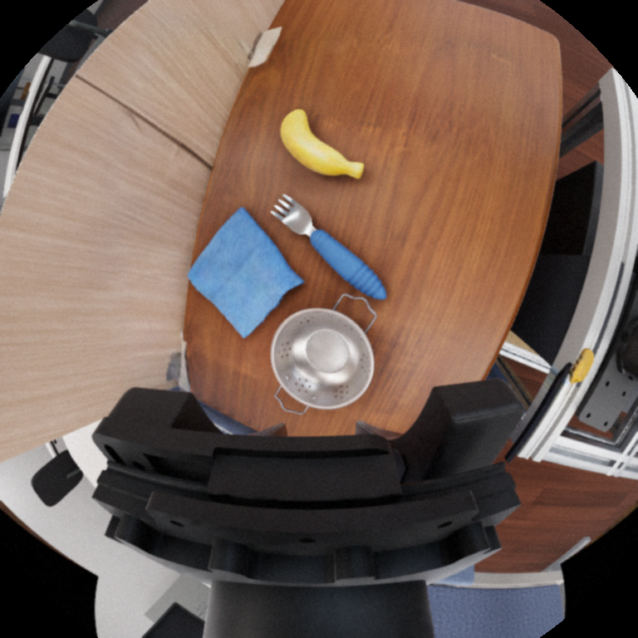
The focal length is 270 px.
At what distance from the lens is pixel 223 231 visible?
0.909ft

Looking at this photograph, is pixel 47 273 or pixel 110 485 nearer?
pixel 110 485

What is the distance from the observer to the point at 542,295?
11.58 inches

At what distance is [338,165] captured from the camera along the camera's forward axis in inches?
8.18

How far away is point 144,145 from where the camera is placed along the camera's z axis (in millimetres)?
181

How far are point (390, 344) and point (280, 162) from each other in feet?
0.715

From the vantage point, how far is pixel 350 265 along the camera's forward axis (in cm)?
23.3

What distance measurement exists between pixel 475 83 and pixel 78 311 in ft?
1.473

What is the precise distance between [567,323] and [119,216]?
0.492 m

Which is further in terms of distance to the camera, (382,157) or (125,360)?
(125,360)

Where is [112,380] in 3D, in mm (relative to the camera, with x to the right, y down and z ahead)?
(-248, 73, 249)

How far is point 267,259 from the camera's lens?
0.266 m

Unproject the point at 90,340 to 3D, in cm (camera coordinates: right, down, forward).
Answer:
(-23.9, 2.2, 20.8)

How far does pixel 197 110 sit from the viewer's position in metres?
0.212

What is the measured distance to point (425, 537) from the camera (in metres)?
0.030

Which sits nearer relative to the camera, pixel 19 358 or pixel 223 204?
pixel 19 358

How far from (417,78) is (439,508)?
0.314 m
